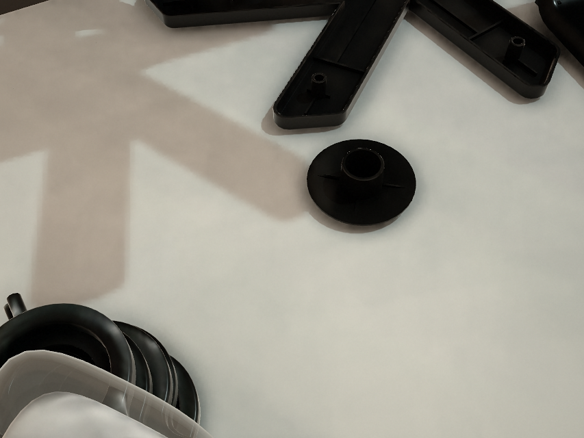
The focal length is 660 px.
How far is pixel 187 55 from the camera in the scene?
0.366 m

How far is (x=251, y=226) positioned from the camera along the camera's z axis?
0.299 metres

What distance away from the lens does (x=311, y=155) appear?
32.3cm

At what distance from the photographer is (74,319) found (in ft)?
0.721

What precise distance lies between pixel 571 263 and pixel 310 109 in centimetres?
14.3

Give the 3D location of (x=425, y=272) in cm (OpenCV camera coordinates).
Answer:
(5.7, 2.3, 28.5)

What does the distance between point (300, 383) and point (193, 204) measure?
100 millimetres

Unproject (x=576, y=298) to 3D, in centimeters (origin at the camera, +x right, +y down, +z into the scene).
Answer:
(11.8, 3.3, 27.7)

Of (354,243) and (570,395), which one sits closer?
(570,395)

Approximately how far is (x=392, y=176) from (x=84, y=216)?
0.478 ft

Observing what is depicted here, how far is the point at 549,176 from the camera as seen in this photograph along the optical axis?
1.029ft

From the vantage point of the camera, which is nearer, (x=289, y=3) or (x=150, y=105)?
(x=150, y=105)

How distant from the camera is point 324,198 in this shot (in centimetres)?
30.2

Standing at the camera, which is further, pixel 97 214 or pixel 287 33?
pixel 287 33

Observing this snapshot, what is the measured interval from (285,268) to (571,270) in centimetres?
12.2

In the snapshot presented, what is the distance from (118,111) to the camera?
34.2 centimetres

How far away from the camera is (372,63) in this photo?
13.58 inches
